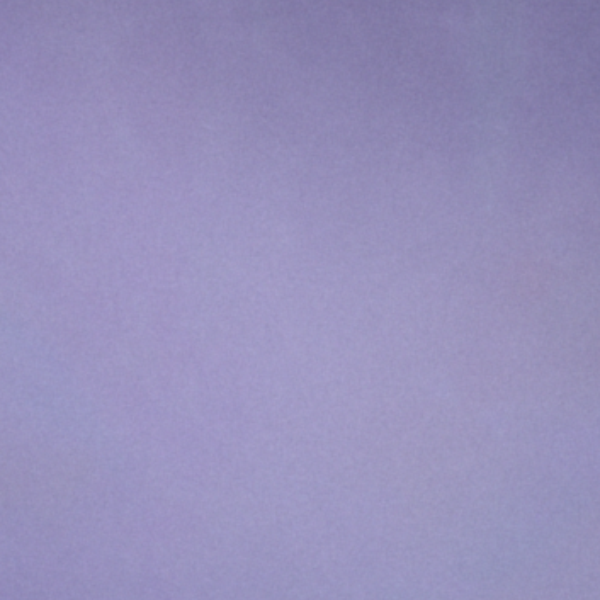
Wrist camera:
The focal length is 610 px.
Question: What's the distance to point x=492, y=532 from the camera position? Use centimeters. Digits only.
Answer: 18.7

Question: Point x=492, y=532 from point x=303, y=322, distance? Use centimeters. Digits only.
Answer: 9.4

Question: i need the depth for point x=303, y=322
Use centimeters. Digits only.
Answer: 16.0

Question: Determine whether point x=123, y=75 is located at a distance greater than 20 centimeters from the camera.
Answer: no

